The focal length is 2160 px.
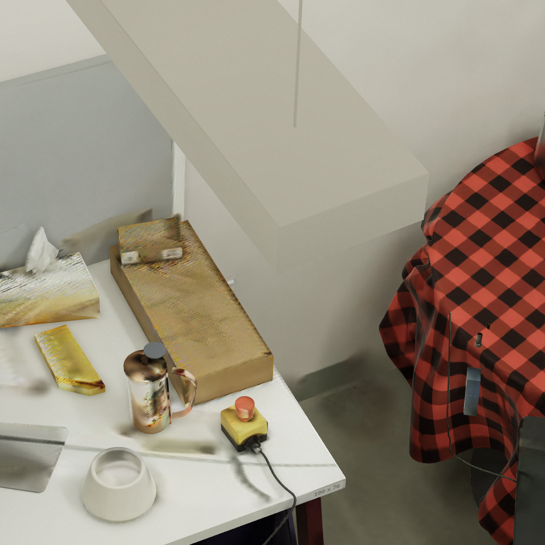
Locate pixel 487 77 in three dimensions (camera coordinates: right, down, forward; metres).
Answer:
(0.488, -0.443, 4.903)

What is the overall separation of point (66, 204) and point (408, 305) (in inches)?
33.44

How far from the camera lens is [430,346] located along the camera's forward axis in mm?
4679

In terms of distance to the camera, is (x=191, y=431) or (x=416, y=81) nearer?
(x=191, y=431)

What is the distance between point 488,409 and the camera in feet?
15.300

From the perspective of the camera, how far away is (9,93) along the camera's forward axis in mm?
4235

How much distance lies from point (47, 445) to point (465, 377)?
931 millimetres

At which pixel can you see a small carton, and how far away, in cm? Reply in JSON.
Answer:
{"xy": [158, 247], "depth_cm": 455.1}

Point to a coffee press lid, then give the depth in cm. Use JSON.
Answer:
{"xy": [152, 369], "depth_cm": 424.2}

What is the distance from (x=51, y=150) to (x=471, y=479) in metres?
1.464

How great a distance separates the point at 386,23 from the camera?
4638mm

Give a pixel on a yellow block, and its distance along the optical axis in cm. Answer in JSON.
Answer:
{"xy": [65, 346], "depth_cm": 448.2}

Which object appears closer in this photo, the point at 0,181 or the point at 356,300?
the point at 0,181

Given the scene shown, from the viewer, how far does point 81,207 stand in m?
4.537

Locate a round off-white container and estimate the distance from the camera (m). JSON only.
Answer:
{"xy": [119, 484], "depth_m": 4.241}

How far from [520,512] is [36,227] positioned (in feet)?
3.850

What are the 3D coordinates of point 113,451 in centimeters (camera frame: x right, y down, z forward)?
(-31.0, 34.9, 420.5)

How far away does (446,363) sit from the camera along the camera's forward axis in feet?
15.132

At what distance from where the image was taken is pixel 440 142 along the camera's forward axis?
16.345ft

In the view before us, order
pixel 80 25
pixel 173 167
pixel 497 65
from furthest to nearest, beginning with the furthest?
pixel 497 65
pixel 173 167
pixel 80 25

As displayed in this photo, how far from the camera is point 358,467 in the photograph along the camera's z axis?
5.265m

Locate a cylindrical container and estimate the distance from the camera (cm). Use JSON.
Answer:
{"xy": [148, 401], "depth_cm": 427.1}

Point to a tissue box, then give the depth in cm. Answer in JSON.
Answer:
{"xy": [50, 282], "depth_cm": 453.2}
